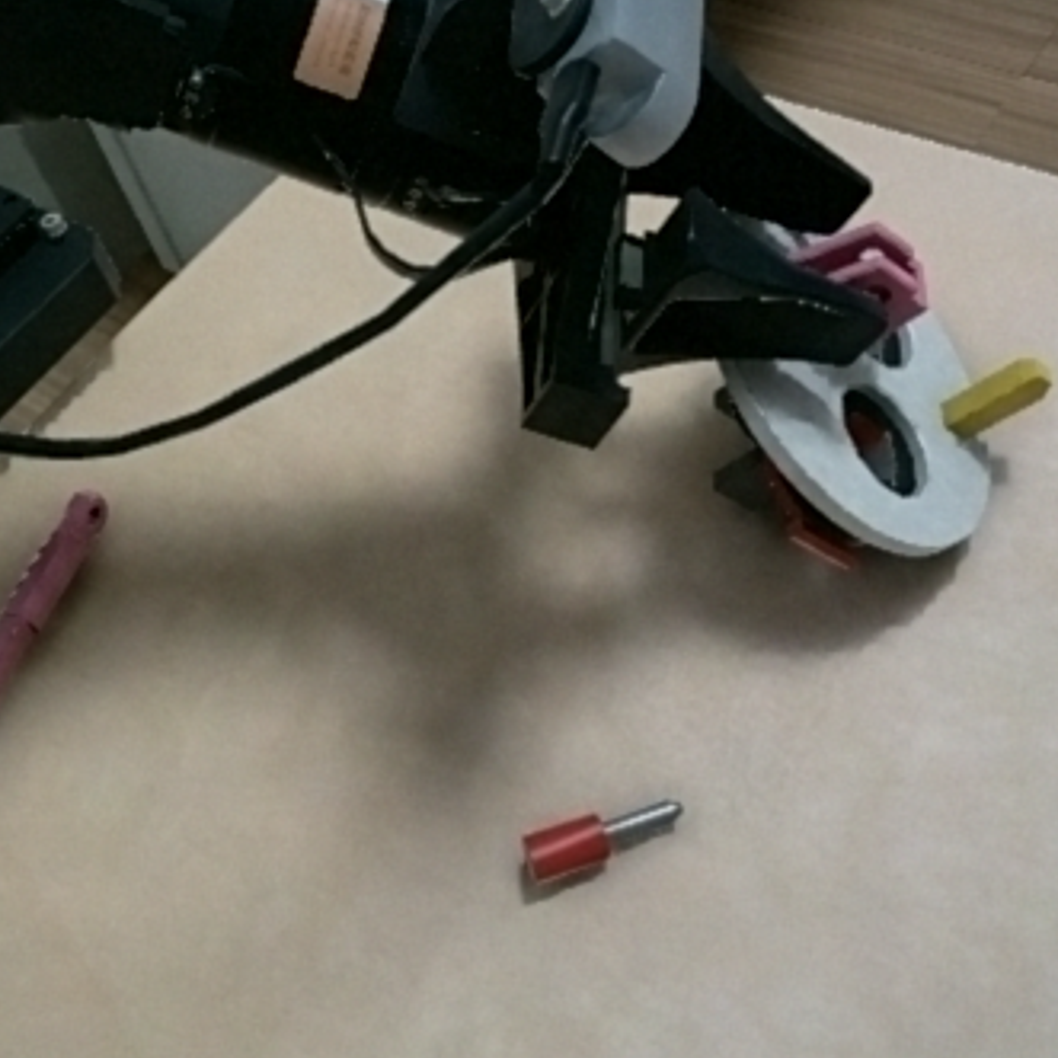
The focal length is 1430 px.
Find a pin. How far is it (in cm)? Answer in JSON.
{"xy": [592, 839], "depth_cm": 38.1}
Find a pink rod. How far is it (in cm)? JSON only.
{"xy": [46, 586], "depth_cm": 46.7}
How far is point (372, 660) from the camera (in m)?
0.443
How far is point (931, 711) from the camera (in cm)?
40.2
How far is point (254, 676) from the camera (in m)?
0.446
